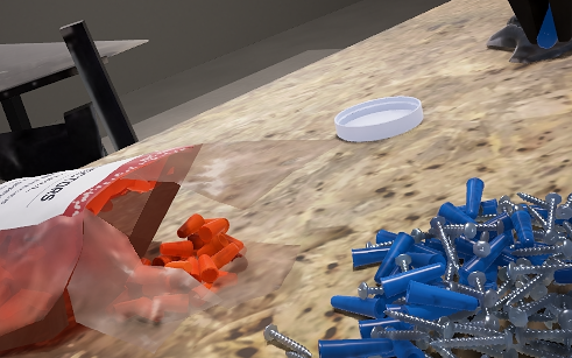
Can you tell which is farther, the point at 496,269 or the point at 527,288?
the point at 496,269

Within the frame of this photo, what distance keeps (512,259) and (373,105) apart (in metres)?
0.303

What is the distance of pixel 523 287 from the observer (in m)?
0.308

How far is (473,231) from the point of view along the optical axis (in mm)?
346

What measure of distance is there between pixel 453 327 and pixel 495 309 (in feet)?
0.099

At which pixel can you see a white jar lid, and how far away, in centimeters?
(378, 111), 62.3 centimeters

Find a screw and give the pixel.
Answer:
(435, 224)

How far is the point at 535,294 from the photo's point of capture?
313 millimetres

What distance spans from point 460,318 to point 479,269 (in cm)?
3.1

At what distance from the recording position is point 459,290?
12.30 inches

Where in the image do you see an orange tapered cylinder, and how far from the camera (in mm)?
[189,225], 424 mm

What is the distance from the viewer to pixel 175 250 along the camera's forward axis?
0.414 meters

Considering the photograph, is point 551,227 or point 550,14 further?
point 551,227

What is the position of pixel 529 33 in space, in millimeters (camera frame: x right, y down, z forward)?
(76, -45, 236)

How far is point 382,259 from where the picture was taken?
37.9 cm

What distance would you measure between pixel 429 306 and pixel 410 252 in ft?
0.221

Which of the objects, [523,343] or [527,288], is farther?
[527,288]

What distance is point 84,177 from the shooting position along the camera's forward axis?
39.7 centimetres

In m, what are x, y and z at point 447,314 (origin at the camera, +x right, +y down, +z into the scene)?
(0.066, 0.055, 0.308)

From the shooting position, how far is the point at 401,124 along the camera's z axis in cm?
56.0
